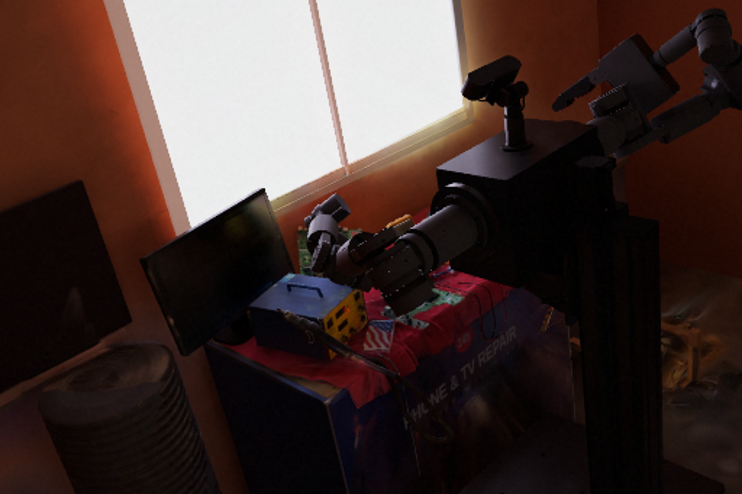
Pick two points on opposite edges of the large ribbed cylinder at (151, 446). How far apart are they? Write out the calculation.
Actual size ≈ 34.0 cm
Edge pixels: (68, 476), (199, 430)
Size in pixels = √((199 - 68)² + (476 - 430)²) = 139 px
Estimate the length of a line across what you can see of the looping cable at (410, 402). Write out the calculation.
Actual size ≈ 28.7 cm
Edge pixels: (368, 356), (446, 441)
Size in pixels = √((446 - 368)² + (441 - 356)²) = 115 px
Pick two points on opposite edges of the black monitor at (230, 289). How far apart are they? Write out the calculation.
Actual size ≈ 37.4 cm
Edge pixels: (200, 221), (252, 338)
Size in pixels = √((252 - 200)² + (338 - 221)²) = 128 px
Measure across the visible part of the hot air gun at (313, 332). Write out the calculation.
Actual size ≈ 22.2 cm
Edge pixels: (276, 307), (348, 355)
Size in pixels = √((348 - 276)² + (355 - 307)²) = 87 px
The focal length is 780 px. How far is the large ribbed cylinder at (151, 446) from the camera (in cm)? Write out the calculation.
Distance = focal length · actual size / size in pixels = 780 · 34.0 / 139 = 190.8 cm
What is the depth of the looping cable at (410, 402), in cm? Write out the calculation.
Distance = focal length · actual size / size in pixels = 780 · 28.7 / 115 = 194.7 cm
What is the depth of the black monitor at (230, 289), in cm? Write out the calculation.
Distance = focal length · actual size / size in pixels = 780 · 37.4 / 128 = 227.9 cm
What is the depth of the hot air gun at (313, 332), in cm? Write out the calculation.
Distance = focal length · actual size / size in pixels = 780 · 22.2 / 87 = 199.0 cm
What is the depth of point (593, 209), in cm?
152.7
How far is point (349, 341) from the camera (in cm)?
212.5
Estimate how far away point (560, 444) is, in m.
2.18
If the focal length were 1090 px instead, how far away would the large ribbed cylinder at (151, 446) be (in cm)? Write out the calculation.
Distance = focal length · actual size / size in pixels = 1090 · 34.0 / 139 = 266.6 cm
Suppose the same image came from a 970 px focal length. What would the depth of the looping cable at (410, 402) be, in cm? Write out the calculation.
Distance = focal length · actual size / size in pixels = 970 · 28.7 / 115 = 242.1 cm
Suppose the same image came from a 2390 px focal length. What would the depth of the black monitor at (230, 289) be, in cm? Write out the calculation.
Distance = focal length · actual size / size in pixels = 2390 · 37.4 / 128 = 698.3 cm
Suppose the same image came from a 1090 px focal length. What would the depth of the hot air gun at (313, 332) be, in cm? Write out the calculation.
Distance = focal length · actual size / size in pixels = 1090 · 22.2 / 87 = 278.1 cm
